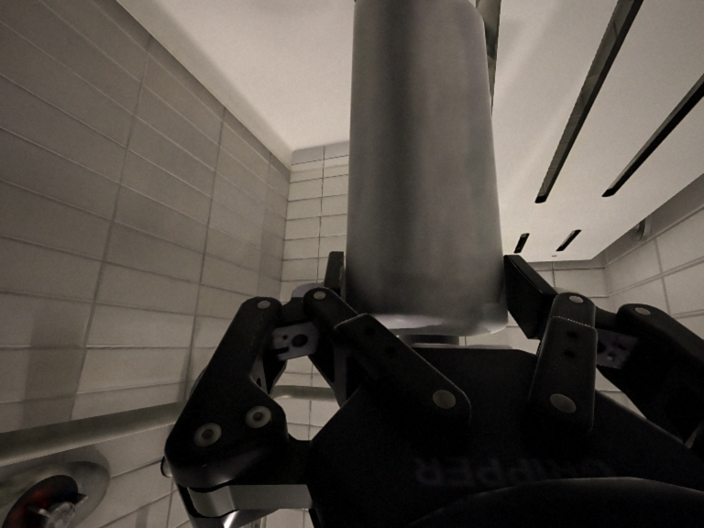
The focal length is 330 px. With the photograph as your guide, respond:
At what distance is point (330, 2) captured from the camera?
0.719 meters

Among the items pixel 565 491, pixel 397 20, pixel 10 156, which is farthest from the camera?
pixel 10 156

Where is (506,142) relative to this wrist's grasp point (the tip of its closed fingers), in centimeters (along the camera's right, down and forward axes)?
(14.1, -13.7, 20.7)

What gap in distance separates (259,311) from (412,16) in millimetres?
142

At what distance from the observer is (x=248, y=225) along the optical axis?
3.244ft

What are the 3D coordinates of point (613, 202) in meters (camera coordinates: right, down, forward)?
(0.405, -0.096, 0.513)

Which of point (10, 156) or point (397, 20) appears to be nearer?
point (397, 20)

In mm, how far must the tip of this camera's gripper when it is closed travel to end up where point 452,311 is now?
50

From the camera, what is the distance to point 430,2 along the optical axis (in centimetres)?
15.4

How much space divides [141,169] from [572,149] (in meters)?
0.738

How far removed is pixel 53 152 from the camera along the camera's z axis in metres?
0.526

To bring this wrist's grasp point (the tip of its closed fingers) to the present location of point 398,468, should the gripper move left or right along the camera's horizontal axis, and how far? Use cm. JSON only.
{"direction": "left", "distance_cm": 2.5}

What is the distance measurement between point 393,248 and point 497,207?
0.067m

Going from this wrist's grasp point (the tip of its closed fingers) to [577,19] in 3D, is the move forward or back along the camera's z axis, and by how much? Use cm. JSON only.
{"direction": "forward", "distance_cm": 6.6}

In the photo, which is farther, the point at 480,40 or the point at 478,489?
the point at 480,40

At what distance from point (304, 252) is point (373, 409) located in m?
1.078

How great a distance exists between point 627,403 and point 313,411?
79.4 cm

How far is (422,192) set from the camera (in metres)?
0.128

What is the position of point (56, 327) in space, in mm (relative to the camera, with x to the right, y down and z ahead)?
(-460, 99, 516)

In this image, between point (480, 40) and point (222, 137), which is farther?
point (222, 137)

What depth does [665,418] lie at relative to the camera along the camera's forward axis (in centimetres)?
9.7

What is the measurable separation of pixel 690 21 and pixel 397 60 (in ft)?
0.828

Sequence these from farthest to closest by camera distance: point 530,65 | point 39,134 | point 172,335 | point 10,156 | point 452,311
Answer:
point 172,335 > point 39,134 > point 10,156 > point 530,65 > point 452,311

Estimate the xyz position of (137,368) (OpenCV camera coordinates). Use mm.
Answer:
(-412, 200, 639)

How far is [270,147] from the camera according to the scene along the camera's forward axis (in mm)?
1117

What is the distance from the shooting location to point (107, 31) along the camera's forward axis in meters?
0.616

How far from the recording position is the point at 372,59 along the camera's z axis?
15.0 centimetres
